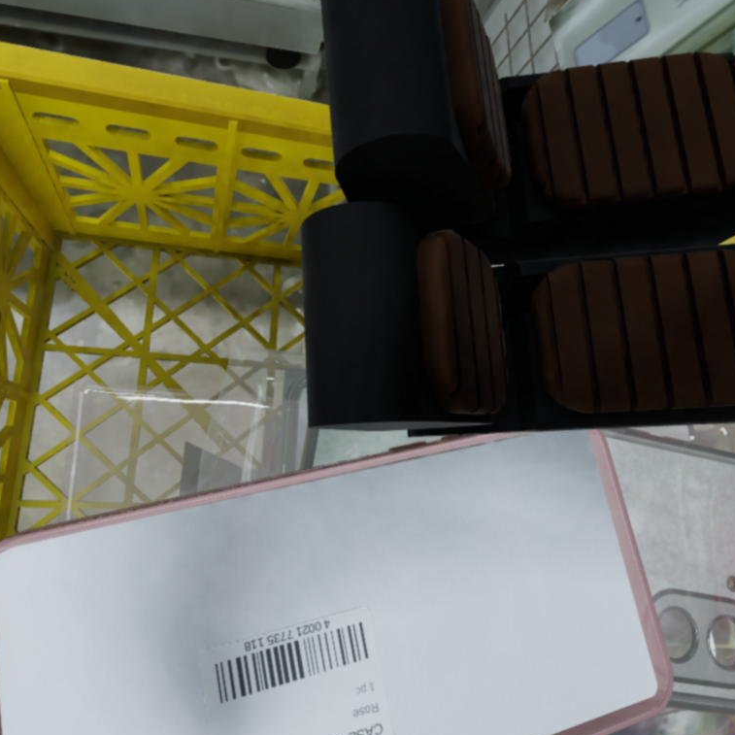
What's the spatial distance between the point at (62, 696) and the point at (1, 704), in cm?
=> ~1.2 centimeters
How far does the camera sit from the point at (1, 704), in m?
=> ~0.111 meters
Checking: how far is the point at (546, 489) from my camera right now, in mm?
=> ~158 millimeters
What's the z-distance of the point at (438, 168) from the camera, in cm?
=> ~5.1 centimeters
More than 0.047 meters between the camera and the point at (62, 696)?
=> Yes
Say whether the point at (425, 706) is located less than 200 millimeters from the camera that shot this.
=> Yes
